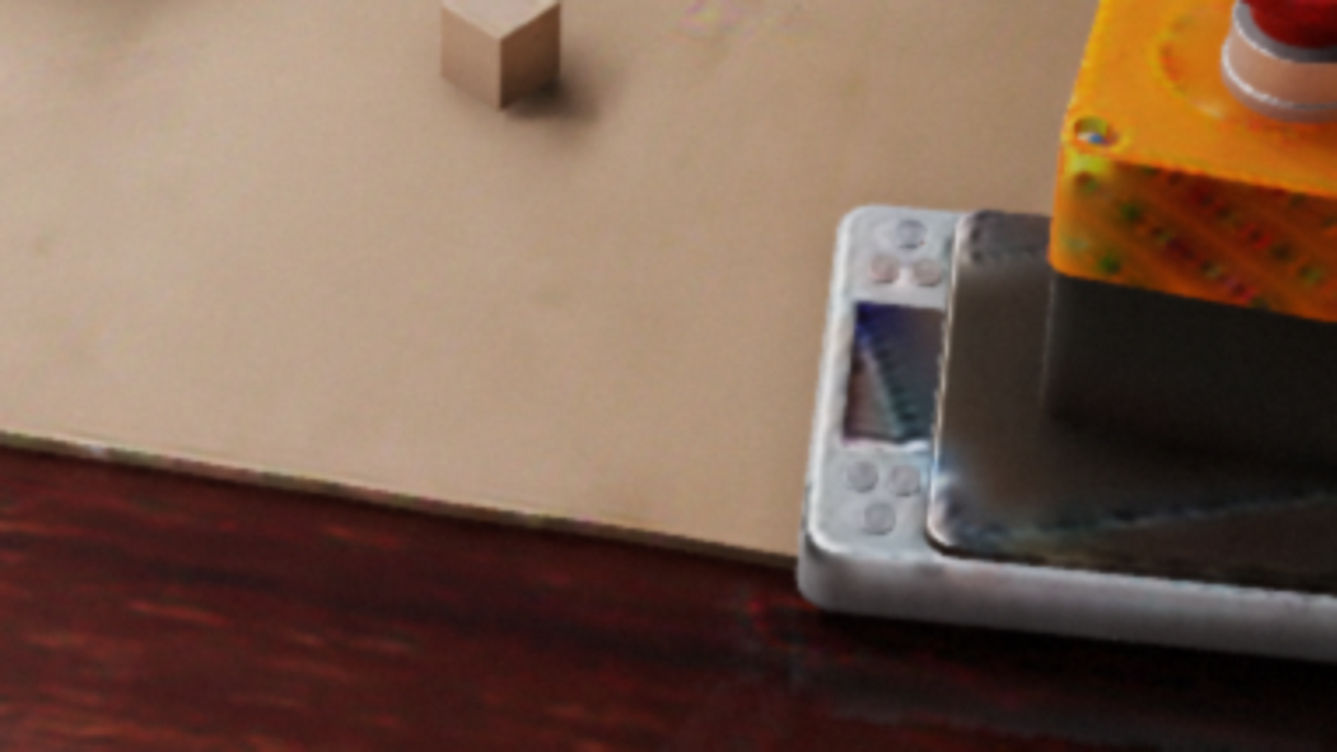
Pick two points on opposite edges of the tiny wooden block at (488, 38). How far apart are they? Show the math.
Physical size: about 2.5 cm
Edges: (441, 38), (559, 38)
Size in pixels = 559 - 441 = 118 px
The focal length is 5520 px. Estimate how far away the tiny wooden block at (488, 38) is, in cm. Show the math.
Distance from the camera = focal length * physical size / size in pixels = 5520 * 2.5 / 118 = 116.9 cm
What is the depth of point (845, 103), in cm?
118.1
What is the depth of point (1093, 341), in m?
1.053
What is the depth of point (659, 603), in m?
1.070
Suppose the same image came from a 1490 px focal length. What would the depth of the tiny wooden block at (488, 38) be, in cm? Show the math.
Distance from the camera = focal length * physical size / size in pixels = 1490 * 2.5 / 118 = 31.6 cm
